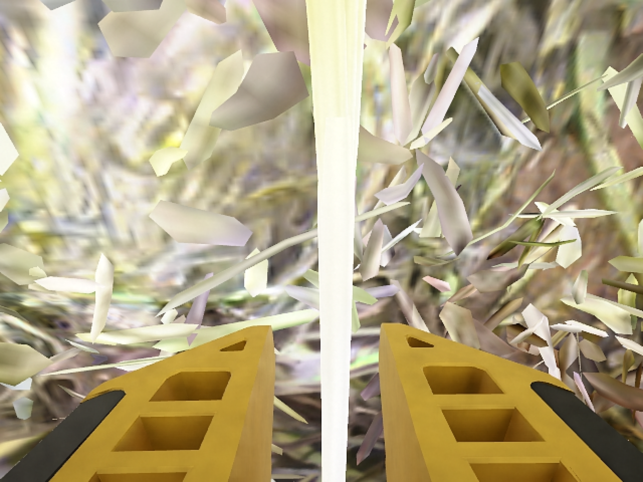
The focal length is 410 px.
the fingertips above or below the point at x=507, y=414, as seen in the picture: Above
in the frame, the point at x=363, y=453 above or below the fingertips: Below
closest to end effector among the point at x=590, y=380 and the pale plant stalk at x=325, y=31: The pale plant stalk at x=325, y=31
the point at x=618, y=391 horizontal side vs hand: Right
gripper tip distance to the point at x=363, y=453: 12.1 centimetres
